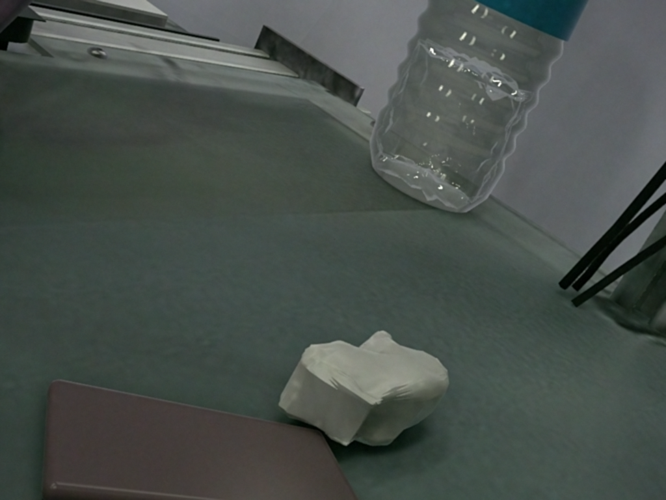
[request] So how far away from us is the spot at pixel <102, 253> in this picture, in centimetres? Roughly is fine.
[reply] Approximately 20 cm.
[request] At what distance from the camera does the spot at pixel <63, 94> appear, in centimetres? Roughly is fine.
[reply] It's 28 cm away.
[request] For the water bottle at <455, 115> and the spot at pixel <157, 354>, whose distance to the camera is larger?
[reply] The water bottle at <455, 115>, it's more distant.
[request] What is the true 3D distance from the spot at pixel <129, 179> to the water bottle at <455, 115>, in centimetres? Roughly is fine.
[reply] approx 15 cm
